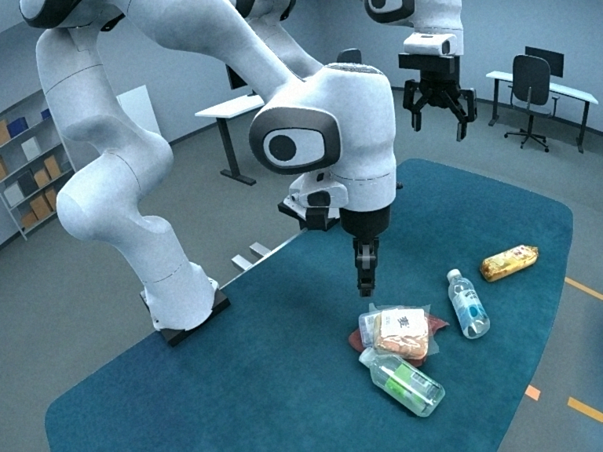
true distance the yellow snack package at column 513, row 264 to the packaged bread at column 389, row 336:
382 mm.
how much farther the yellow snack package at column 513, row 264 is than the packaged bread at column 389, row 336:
122 mm.
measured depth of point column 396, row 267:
654 mm.
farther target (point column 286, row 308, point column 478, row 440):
Point column 286, row 308.
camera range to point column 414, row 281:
612 mm.
